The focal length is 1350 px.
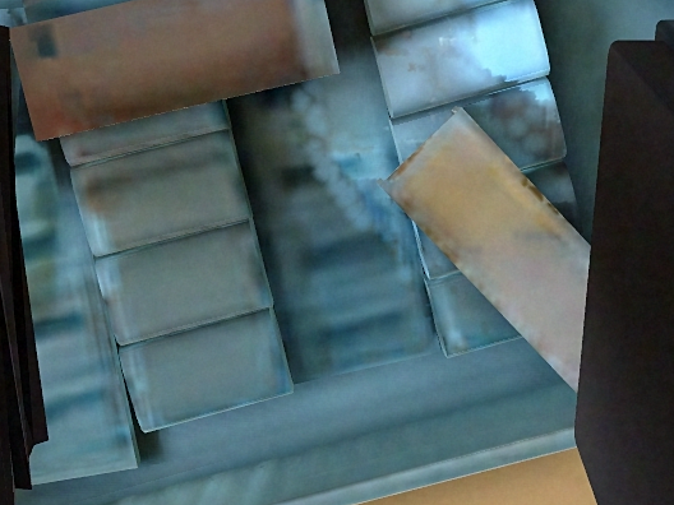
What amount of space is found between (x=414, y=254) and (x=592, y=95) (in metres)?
0.028

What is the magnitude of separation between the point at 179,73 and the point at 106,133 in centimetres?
1.3

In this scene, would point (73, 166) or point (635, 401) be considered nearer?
point (635, 401)

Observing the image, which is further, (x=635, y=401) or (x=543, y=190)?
(x=543, y=190)

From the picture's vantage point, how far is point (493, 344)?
0.513 ft

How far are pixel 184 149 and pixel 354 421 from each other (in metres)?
0.039

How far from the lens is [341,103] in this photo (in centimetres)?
15.6

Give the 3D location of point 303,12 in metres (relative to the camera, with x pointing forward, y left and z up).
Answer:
(0.143, 0.004, 0.025)

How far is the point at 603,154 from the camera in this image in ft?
0.267

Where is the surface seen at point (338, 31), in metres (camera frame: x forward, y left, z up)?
(0.155, 0.000, 0.025)

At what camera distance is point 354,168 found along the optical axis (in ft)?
0.516

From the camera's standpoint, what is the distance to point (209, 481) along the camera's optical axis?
6.27 inches

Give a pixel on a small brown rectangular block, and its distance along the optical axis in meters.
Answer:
(272, 43), 0.143 meters

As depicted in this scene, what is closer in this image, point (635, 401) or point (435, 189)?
point (635, 401)

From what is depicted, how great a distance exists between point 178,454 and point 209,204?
33 millimetres

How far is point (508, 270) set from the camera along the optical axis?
14.7 cm

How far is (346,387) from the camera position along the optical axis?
0.163m

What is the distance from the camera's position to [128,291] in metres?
0.152
